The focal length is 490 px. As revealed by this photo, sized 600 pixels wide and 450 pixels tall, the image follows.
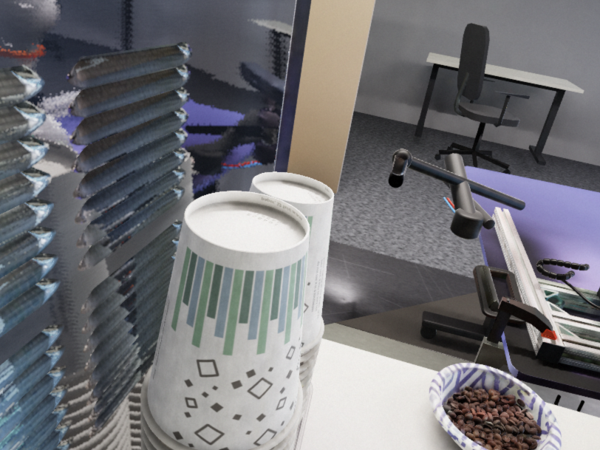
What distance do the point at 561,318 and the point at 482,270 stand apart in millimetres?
194

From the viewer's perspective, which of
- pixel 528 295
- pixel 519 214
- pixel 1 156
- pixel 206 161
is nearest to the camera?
pixel 1 156

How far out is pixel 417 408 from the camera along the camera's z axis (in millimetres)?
591

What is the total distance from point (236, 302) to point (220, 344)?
0.023 m

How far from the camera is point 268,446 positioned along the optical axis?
0.829ft

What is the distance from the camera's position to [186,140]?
0.947 ft

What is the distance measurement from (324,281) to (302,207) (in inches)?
2.81

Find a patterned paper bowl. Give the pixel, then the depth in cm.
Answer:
(508, 391), 60.6 cm

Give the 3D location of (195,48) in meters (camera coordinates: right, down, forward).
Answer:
(-0.057, -0.097, 0.270)

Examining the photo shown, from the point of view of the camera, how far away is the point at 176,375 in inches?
9.29

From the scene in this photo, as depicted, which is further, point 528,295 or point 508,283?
point 508,283

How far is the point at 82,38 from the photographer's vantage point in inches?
7.15

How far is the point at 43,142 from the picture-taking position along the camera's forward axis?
0.580 ft

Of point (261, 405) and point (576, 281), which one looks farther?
point (576, 281)

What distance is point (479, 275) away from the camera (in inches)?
42.43

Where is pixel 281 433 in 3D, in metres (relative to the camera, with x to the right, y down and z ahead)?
(-0.010, 0.111, 0.260)

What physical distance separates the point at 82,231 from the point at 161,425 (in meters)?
0.109

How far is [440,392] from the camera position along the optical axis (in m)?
0.571
